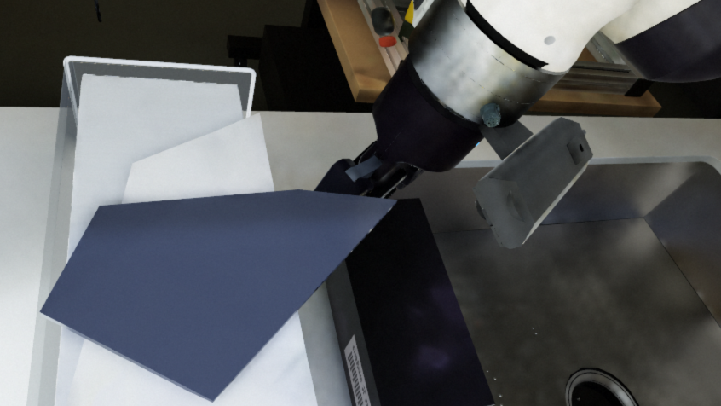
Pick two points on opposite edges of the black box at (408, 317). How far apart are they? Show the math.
True size: about 10.2 cm
Endpoints: (336, 335), (459, 306)
Apparent size = sqrt((459 - 336)^2 + (335 - 306)^2) = 126 px
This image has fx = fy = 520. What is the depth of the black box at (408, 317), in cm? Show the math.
Distance from the camera = focal length * true size / apparent size = 520 * 10.2 / 126 = 42.1 cm
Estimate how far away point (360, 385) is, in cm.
38.4
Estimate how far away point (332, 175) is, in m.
0.34
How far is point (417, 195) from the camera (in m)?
0.66
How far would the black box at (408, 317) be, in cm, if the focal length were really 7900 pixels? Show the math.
Distance from the camera = focal length * true size / apparent size = 7900 * 10.2 / 126 = 639.5 cm
